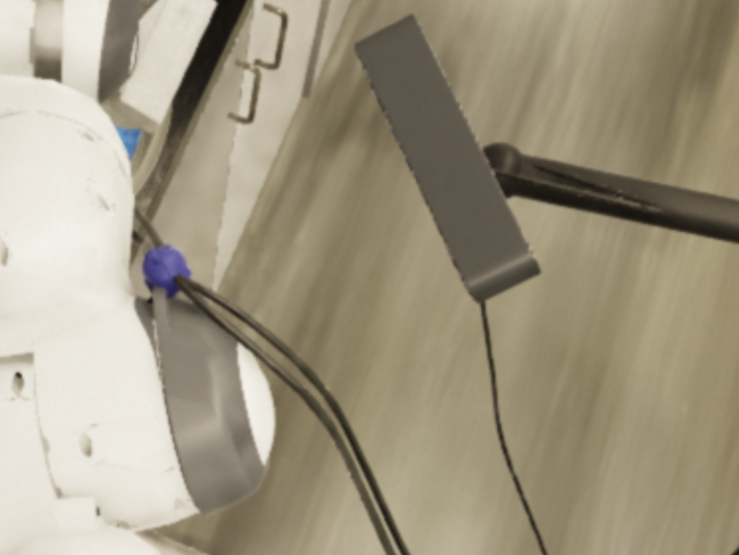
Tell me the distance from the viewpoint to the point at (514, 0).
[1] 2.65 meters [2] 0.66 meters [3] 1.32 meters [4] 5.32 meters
1
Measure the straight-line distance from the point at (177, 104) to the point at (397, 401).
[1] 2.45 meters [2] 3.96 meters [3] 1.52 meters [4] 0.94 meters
4
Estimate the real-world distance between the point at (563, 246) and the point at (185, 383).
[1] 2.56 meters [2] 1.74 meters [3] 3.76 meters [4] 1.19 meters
2
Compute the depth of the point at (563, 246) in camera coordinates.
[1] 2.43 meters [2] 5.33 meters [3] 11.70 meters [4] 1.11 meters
1
